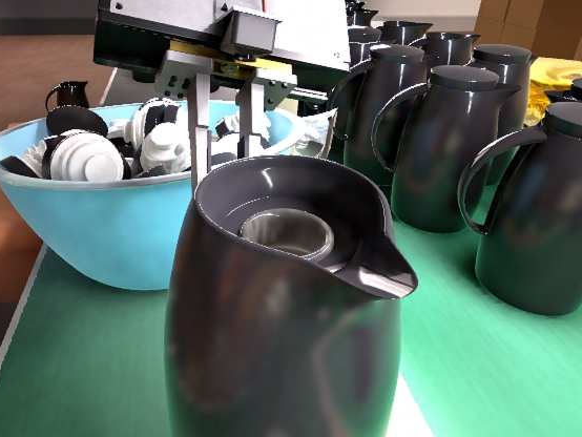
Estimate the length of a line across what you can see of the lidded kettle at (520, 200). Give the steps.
True size ≈ 19.3 cm
Opposite edges: (520, 129), (520, 309)
Size in the image = 309 − 129 = 180 px
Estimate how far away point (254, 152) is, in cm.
25.9
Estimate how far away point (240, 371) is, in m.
0.166
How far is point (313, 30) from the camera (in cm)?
28.2
